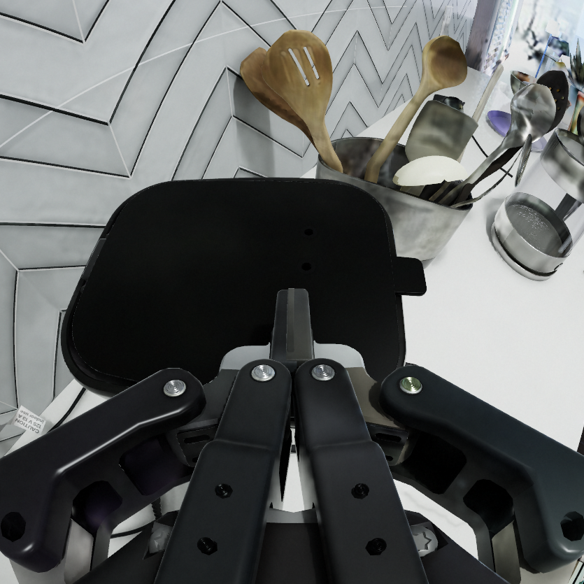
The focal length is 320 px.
**Question:** How far should the fingers shift up or down, in the wrist frame, to be in line with the white rice paddle located at (429,169)? In m, please. Leave out the unit. Use signs: + is down.
**Answer:** -0.024

**Question:** Tell me the sideways distance I'd have to cover to line up with the slotted wooden spoon located at (285,77). In m, please. Leave out the unit. Count right as positive.
**Answer:** -0.009

**Question:** You're trying to reach the grey turner located at (434,119). Move left or right?
**Answer:** right

**Question:** sideways offset the spot at (68,222) vs gripper
In m, please. Leave out the unit. Use signs: + is right.
**Answer:** -0.219

**Question:** Where is the white rice paddle located at (429,169) left-right relative to the gripper fingers, and how far? In m, please. Leave out the unit. Use signs: + is right.
**Answer:** 0.149

**Question:** Estimate how far the large steel spoon located at (524,112) sits to the left or right of the gripper tips. In m, please. Leave out the unit. Count right as positive.
**Answer:** 0.275

**Question:** Where does the wooden spoon located at (436,75) sit, left or right, with respect to the gripper?
**Answer:** right

